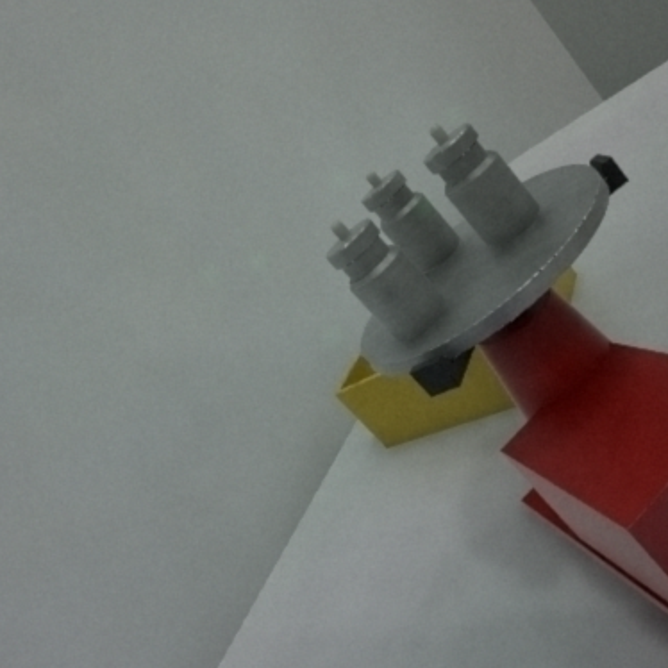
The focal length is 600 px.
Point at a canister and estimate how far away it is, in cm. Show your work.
Position in the image: (409, 222)
Opposite edges: (366, 176), (448, 258)
Apparent span = √((448 − 366)² + (258 − 176)²) = 116 px
Physical span ≈ 4.6 cm
Distance = focal length × physical span ÷ apparent span = 600 × 4.6 ÷ 116 = 23.8 cm
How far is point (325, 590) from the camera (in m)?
0.338
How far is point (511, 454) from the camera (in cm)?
21.1
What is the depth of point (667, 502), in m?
0.156
